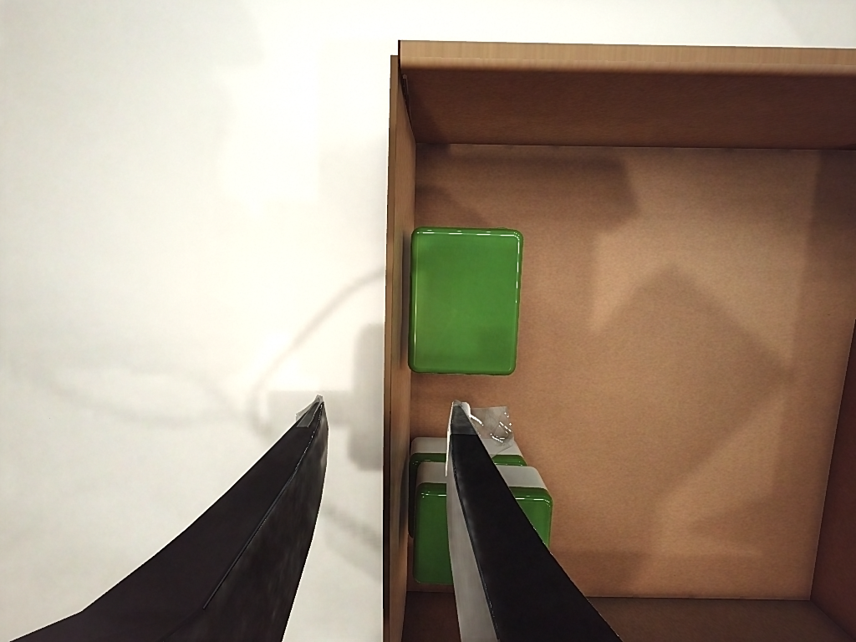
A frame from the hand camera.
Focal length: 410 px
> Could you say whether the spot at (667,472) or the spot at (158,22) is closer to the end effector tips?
the spot at (667,472)
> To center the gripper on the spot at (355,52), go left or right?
left
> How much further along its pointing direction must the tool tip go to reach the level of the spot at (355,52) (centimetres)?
10.8 centimetres
